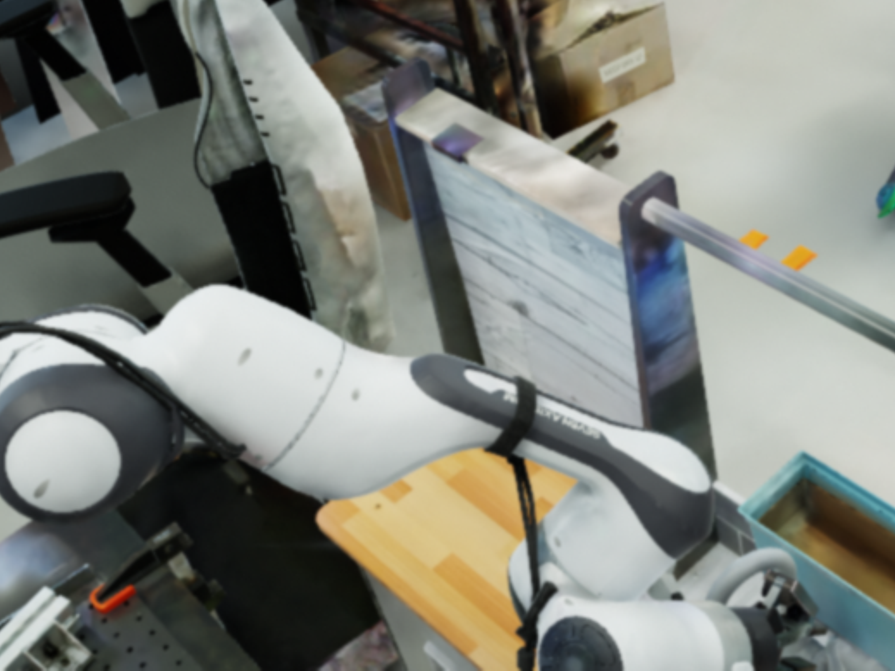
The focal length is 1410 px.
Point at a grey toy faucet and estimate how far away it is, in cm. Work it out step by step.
Position in the image: (733, 571)
Endpoints: (710, 587), (793, 560)
Size in pixels = √((793 - 710)² + (587 - 560)²) = 87 px
Real size ≈ 8.2 cm
Depth = focal length × real size / size in pixels = 1410 × 8.2 / 87 = 132.9 cm
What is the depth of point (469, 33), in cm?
256.4
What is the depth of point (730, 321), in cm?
261.5
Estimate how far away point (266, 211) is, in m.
2.064
